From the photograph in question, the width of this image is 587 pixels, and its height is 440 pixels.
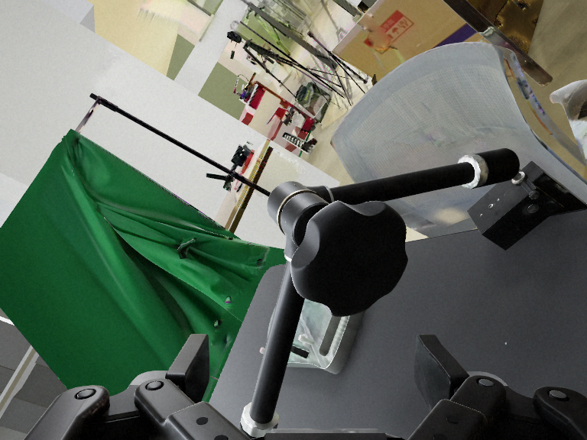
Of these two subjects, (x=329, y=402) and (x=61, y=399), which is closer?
(x=61, y=399)

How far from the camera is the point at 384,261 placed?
0.746ft

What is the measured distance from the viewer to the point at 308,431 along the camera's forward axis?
10.5cm

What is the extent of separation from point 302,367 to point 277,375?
1.170 feet

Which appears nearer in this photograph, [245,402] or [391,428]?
[391,428]

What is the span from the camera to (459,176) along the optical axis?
34.8cm

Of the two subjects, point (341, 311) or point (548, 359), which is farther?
point (548, 359)

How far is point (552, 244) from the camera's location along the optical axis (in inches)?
14.29

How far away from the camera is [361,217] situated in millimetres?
211

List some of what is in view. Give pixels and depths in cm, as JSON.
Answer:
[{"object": "knob", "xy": [340, 257], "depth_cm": 21.5}]

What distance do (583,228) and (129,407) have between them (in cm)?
37.9

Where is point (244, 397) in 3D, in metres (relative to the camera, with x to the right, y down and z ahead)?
(-0.096, 0.347, 0.778)

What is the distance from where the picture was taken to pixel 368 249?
220 mm

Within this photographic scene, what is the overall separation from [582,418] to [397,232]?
0.130 metres

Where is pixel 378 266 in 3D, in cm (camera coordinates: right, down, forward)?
(4.9, 2.6, 22.7)

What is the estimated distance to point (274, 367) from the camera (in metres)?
0.303

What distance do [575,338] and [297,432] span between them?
0.299m

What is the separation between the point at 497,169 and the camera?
35.4cm
